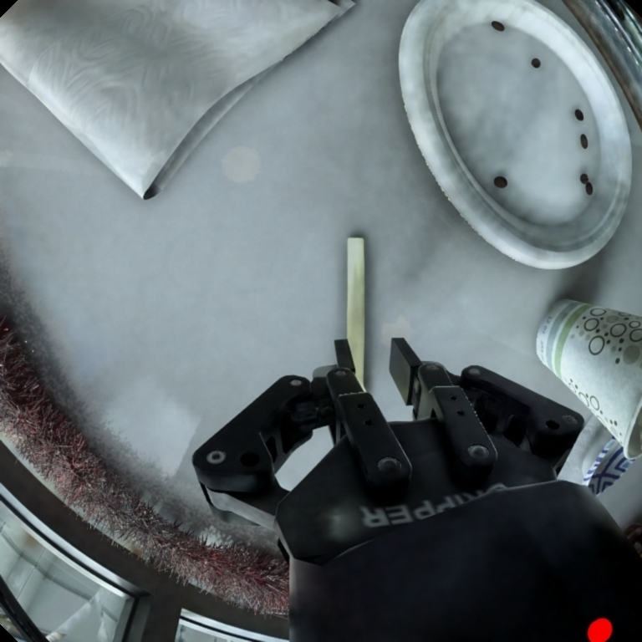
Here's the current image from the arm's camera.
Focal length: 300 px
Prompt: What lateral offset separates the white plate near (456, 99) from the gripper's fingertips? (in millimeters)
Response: right 59

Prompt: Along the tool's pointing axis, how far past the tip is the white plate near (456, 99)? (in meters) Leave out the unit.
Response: 0.025

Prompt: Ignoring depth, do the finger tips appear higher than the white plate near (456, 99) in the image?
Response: no

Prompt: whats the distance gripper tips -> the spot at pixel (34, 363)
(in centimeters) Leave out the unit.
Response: 28.7

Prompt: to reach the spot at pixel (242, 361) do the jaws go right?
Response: no

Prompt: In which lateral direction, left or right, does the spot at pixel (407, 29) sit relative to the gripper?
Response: right

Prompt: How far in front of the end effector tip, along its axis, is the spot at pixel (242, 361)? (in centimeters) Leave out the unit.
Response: 2.2

